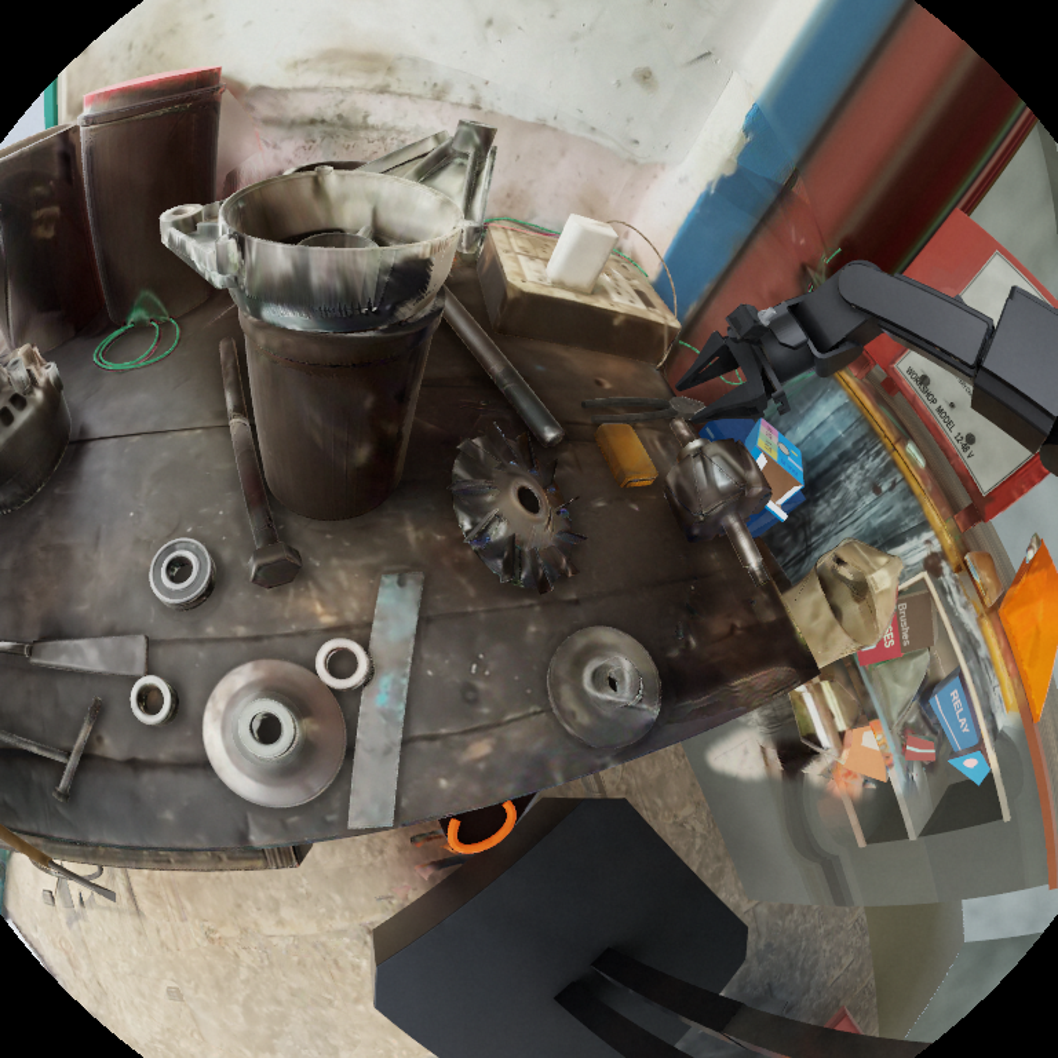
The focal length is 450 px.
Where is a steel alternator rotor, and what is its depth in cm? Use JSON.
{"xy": [706, 478], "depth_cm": 29.9}
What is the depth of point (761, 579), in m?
0.295
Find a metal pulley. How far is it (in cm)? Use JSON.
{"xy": [320, 717], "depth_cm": 19.5}
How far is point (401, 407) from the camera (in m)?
0.217
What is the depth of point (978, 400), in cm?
22.7
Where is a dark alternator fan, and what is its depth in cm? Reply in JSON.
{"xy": [517, 553], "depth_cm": 26.3}
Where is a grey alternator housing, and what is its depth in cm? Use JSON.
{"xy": [350, 241], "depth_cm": 18.1}
